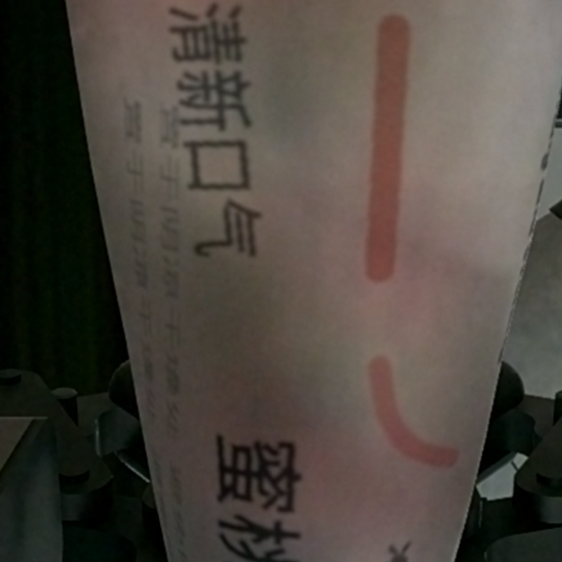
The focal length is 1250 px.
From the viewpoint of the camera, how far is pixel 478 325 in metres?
0.132

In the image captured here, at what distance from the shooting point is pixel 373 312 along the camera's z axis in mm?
128

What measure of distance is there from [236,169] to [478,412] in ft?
0.122

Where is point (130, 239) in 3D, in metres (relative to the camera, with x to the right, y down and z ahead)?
(-0.016, -0.004, 0.134)

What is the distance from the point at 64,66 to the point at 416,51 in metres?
0.527

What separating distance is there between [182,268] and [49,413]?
4.11 inches

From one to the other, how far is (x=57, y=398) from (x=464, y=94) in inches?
5.19

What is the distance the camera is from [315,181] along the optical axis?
12.6 centimetres

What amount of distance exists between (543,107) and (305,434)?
4.2 cm

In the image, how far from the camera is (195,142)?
12.8cm

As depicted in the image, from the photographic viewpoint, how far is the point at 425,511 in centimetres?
13.4

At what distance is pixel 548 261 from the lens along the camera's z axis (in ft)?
1.297

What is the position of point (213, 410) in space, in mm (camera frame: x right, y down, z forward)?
(-7, 14, 133)

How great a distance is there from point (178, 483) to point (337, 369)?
0.024 m

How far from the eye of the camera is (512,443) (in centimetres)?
24.8

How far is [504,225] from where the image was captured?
0.130 metres

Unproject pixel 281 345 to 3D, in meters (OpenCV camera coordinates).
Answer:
(0.000, 0.007, 0.129)

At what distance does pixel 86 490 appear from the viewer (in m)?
0.197
